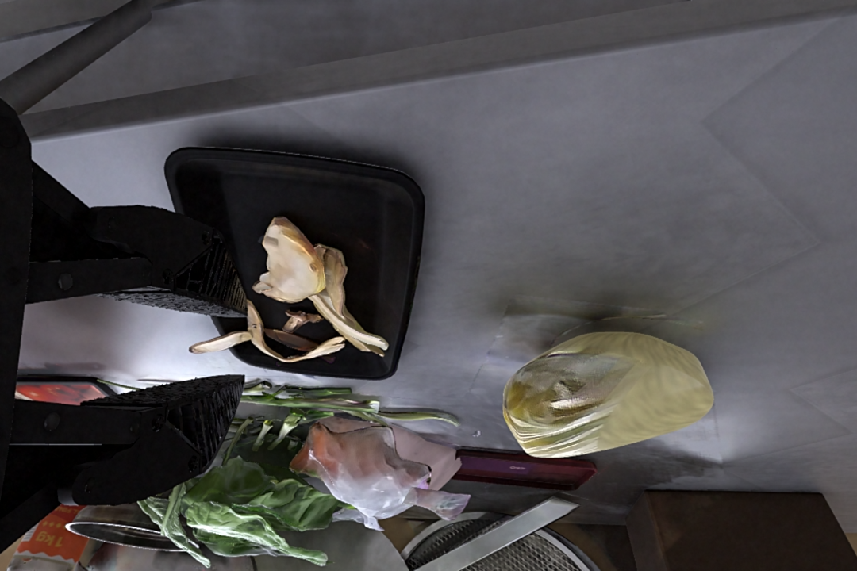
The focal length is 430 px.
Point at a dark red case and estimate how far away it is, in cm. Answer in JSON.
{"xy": [575, 477], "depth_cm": 55.1}
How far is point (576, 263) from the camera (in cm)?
28.1
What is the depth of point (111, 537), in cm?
71.1
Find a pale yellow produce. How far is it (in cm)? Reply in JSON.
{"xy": [626, 385], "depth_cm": 30.1}
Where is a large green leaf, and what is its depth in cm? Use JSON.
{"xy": [216, 526], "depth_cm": 48.5}
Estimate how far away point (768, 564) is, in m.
0.491
